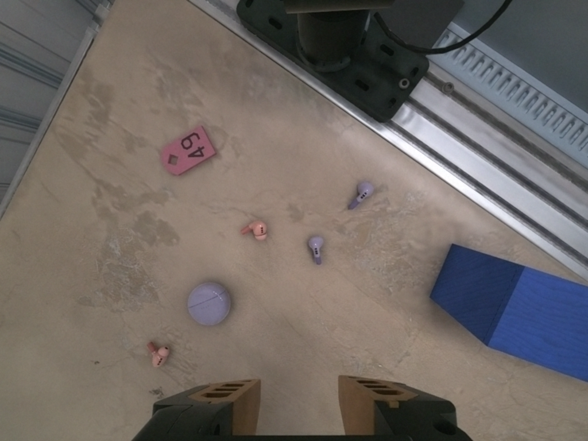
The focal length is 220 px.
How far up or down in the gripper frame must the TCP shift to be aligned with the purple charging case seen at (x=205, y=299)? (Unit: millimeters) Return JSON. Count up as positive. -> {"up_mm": 24}
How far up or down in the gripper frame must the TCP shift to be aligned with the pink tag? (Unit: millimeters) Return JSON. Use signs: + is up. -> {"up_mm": 193}
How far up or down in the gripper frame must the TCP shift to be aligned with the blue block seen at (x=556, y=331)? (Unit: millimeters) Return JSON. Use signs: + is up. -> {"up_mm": 22}
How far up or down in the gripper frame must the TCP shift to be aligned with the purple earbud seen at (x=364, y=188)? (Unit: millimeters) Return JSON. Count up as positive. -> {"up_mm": 146}
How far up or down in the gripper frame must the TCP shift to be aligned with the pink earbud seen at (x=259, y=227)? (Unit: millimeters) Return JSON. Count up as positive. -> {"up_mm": 106}
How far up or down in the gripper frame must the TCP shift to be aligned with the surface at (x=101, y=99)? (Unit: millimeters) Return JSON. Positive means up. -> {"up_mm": 262}
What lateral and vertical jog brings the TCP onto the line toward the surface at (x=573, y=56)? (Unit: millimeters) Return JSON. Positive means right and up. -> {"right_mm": 272, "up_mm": 268}
